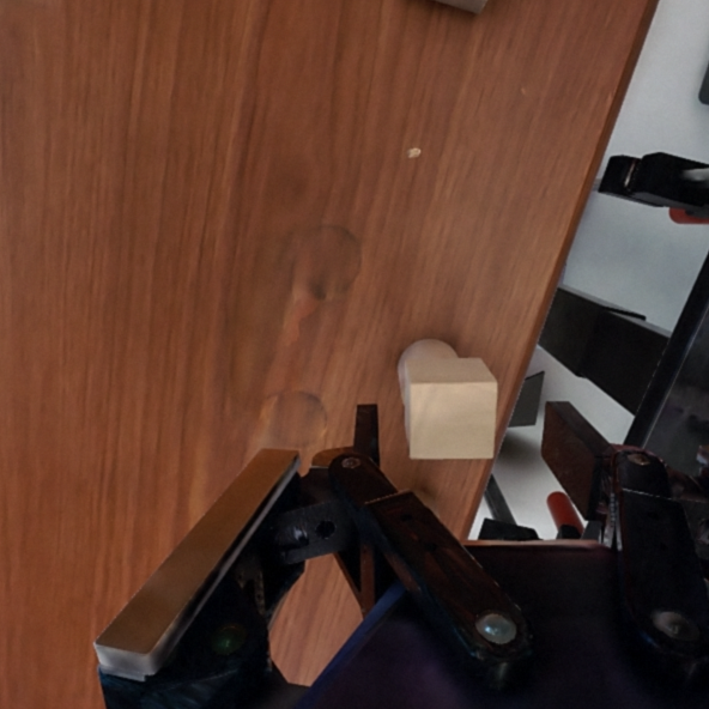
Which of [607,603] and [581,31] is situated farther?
[581,31]

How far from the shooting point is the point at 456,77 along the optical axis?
0.607ft

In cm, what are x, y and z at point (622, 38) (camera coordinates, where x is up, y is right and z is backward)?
(12.1, 10.3, -17.9)

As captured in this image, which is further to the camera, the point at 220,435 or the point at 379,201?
the point at 220,435

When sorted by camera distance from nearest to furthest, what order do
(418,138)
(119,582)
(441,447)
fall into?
(441,447)
(418,138)
(119,582)

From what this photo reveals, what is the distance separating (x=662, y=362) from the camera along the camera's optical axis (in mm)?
253

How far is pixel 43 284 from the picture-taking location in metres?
0.217

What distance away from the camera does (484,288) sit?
209 millimetres

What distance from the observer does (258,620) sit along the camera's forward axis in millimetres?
75

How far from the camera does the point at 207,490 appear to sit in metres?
0.246

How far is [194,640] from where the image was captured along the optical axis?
0.235 ft

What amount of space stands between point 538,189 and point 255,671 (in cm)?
19.4

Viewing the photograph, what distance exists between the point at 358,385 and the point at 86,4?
0.187 metres

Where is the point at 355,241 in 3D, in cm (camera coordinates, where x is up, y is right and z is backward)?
(4.9, 0.0, -20.5)

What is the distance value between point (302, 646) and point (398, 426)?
0.149 meters

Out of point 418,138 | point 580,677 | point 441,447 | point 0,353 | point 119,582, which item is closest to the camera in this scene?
point 580,677

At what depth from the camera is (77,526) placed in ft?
0.839

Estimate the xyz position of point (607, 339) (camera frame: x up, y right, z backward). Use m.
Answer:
(0.015, 0.251, -0.463)

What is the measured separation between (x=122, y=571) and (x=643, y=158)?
37.1 centimetres

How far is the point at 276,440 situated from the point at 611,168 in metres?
0.258

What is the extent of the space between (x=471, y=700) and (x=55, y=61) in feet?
0.807

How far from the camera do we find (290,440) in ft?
0.772

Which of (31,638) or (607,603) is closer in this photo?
(607,603)
